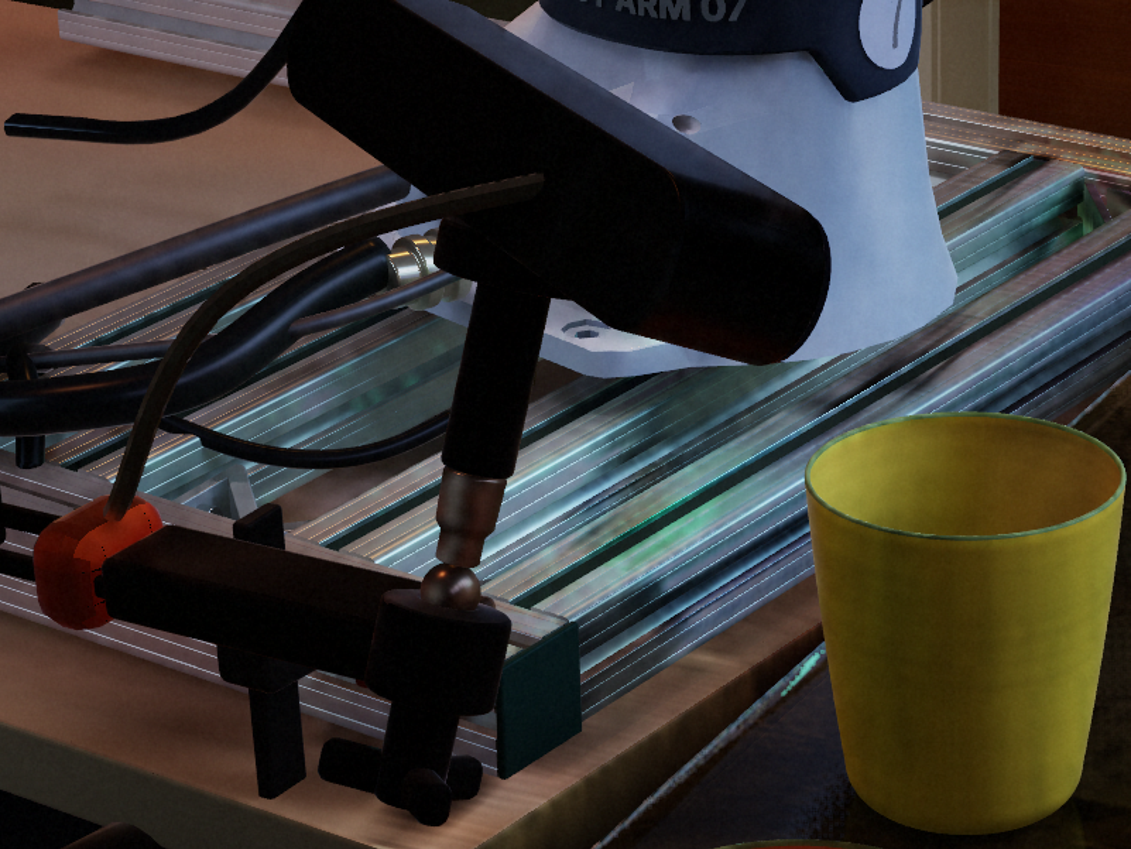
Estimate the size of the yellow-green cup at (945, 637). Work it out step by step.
Physical size ≈ 10.5 cm
Endpoints: (923, 830), (973, 411)
Size in the image = √((973 − 923)² + (830 − 411)²) = 422 px
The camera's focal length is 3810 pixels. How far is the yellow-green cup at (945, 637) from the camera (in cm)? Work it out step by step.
Distance = focal length × physical size / size in the image = 3810 × 10.5 / 422 = 94.8 cm
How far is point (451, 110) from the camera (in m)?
0.744
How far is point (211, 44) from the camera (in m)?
1.787
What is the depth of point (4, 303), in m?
1.298
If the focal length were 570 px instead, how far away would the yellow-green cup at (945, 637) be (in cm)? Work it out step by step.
Distance = focal length × physical size / size in the image = 570 × 10.5 / 422 = 14.2 cm
